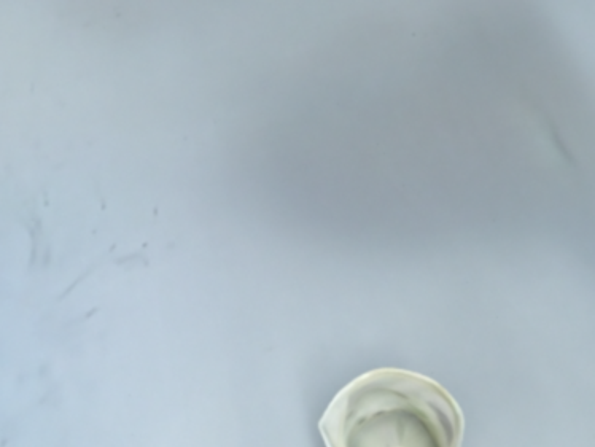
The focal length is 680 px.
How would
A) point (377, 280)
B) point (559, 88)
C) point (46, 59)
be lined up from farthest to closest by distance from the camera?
point (46, 59) → point (559, 88) → point (377, 280)

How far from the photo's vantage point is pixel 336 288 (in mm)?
470

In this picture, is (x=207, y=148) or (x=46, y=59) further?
(x=46, y=59)

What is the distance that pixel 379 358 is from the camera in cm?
43.6

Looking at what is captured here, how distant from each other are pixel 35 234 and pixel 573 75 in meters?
0.447

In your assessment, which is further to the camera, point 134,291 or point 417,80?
point 417,80

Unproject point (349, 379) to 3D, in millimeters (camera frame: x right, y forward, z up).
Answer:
(33, 432, -99)

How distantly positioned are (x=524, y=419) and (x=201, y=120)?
13.61 inches

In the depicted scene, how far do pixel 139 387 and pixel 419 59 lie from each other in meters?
0.350

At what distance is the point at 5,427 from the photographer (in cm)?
44.8

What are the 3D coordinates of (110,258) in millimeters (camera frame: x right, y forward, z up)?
(-135, 510, -25)

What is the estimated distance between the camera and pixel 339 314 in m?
0.458

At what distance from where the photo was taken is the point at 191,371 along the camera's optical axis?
1.478 feet

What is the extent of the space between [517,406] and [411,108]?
10.09 inches

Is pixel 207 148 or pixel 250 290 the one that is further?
pixel 207 148

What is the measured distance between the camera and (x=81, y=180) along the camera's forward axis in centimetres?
55.7

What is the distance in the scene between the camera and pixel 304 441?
414 mm

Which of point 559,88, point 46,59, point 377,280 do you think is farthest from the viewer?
point 46,59

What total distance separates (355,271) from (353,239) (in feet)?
0.087

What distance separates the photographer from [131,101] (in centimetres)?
60.2

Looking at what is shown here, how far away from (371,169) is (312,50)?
148mm

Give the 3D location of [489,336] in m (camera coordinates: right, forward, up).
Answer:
(0.124, 0.434, -0.073)

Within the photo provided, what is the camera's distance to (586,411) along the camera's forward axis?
398mm
